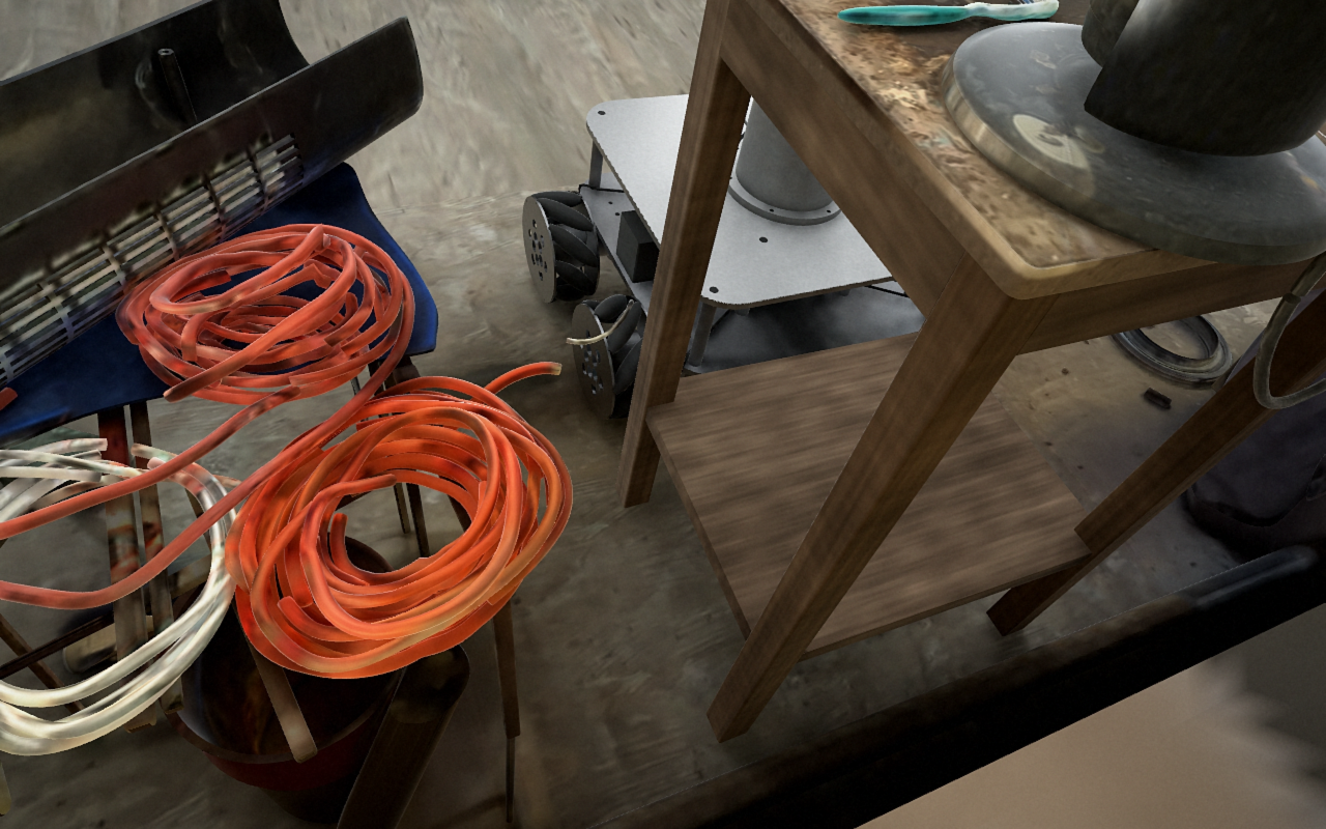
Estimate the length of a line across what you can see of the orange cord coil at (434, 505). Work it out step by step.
Real size ≈ 17.0 cm
Opposite edges: (256, 647), (533, 427)
Size in pixels = √((533 − 256)² + (647 − 427)²) = 354 px
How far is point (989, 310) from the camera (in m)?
0.42
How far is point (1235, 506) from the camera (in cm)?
121.5
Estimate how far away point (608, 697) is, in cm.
96.9
